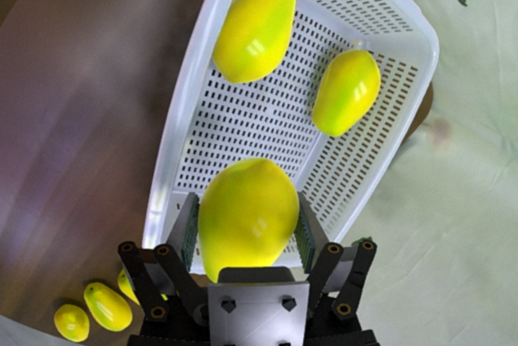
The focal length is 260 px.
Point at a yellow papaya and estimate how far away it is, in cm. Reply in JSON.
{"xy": [255, 221], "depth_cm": 14.6}
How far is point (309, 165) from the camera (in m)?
0.371
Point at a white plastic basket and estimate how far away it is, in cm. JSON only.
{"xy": [406, 47], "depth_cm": 25.0}
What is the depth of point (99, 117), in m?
0.250
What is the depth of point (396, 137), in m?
0.272
